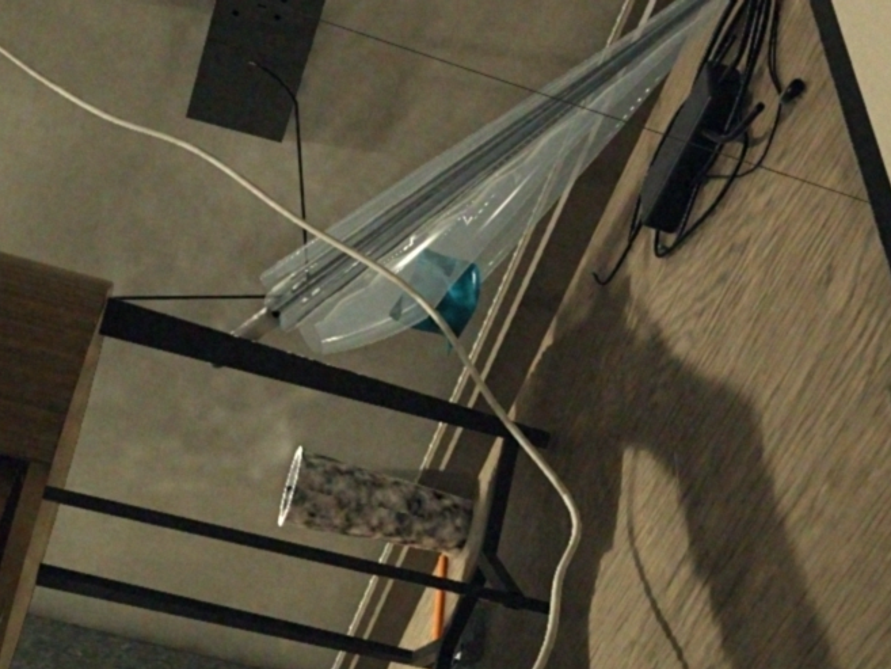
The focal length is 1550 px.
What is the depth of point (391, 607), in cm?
186.7
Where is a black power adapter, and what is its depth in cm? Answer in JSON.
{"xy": [716, 117], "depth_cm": 118.4}
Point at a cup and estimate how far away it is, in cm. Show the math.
Position in the image: (349, 501)
Opposite edges: (286, 484), (469, 530)
Size in the image = √((469 - 286)² + (530 - 484)²) = 189 px
True size ≈ 20.9 cm
Depth = focal length × true size / size in the image = 1550 × 20.9 / 189 = 171.4 cm
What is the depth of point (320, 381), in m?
1.416
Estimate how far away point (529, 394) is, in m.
1.606
